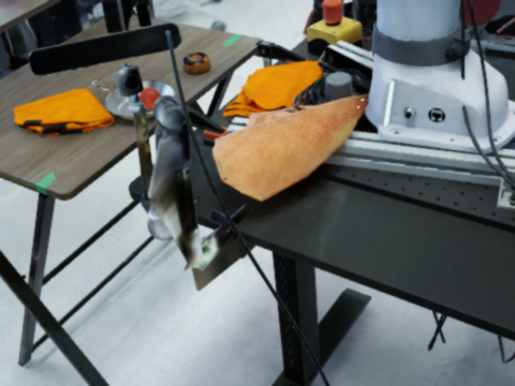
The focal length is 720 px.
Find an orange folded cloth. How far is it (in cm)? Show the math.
Location: (48, 121)
Opposite edges: (20, 127), (101, 105)
Span in the image = sqrt((101 - 20)^2 + (127 - 105)^2) = 84 px
Physical span ≈ 16.0 cm
Distance = focal length * physical span / span in the image = 720 * 16.0 / 84 = 137.1 cm
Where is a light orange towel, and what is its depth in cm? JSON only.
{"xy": [264, 149], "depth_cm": 102.6}
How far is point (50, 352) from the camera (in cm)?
184.9
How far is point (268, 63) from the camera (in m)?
1.383
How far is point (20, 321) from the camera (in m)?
1.954
